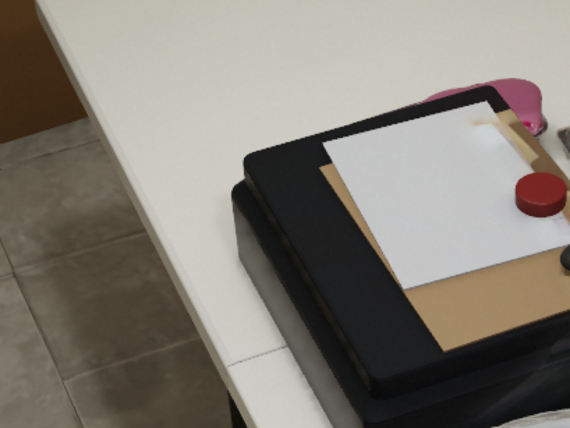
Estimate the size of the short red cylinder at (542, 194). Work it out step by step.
True size ≈ 5.9 cm
Edges: (514, 194), (567, 194)
Size in pixels = 567 - 514 = 53 px
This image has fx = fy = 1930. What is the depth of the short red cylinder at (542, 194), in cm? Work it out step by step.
Distance from the camera = focal length * true size / size in pixels = 1930 * 5.9 / 53 = 214.8 cm
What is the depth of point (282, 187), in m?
2.244
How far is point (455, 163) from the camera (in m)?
2.250
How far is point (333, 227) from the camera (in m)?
2.185
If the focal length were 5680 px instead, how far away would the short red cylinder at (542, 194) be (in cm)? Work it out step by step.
Distance from the camera = focal length * true size / size in pixels = 5680 * 5.9 / 53 = 632.3 cm
